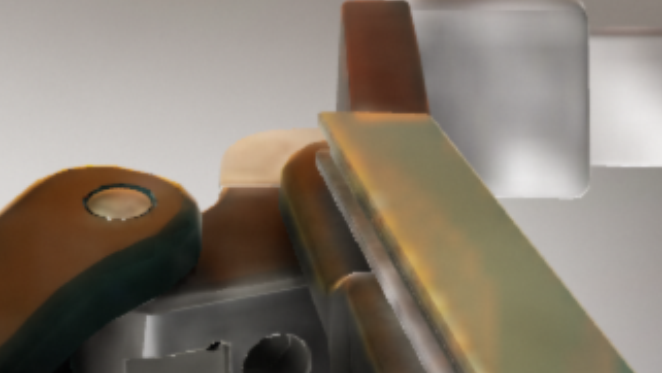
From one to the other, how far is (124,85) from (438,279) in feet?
0.615

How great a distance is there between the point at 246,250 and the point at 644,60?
0.065m

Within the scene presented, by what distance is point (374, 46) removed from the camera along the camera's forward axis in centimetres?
15.5

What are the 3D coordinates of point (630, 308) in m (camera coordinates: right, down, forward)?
(0.054, 0.022, 0.296)

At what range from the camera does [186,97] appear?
0.276 meters

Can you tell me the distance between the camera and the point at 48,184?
12.2 centimetres

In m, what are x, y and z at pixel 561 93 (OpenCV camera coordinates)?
(0.025, -0.010, 0.172)

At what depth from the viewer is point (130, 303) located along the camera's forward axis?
11.4 cm

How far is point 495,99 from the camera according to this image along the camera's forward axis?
0.172 meters

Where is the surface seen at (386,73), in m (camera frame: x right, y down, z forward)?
(0.005, -0.011, 0.150)

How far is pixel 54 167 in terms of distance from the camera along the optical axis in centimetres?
27.9

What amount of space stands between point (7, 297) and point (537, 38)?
3.14 inches

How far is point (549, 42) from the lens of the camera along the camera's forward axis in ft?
0.558

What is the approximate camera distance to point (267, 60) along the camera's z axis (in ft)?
0.899

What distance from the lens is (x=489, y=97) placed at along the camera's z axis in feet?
0.564
